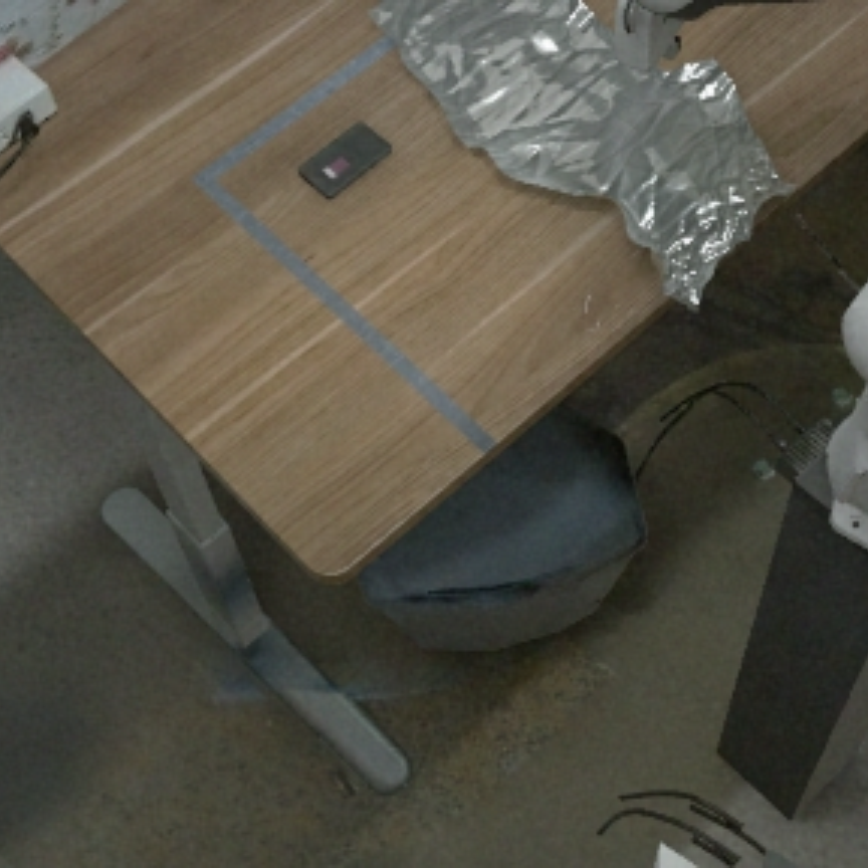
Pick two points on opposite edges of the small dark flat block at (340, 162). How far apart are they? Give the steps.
Real size ≈ 10.0 cm
Endpoints: (311, 186), (379, 133)
Size in the image = √((379 − 311)² + (186 − 133)²) = 86 px
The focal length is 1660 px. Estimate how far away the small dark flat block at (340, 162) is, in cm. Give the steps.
Depth = focal length × real size ÷ size in the image = 1660 × 10.0 ÷ 86 = 193.0 cm
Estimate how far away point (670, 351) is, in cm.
271.7
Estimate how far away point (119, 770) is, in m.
2.439
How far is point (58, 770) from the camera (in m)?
2.445
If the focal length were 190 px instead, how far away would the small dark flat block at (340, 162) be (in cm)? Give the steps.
Depth = focal length × real size ÷ size in the image = 190 × 10.0 ÷ 86 = 22.1 cm
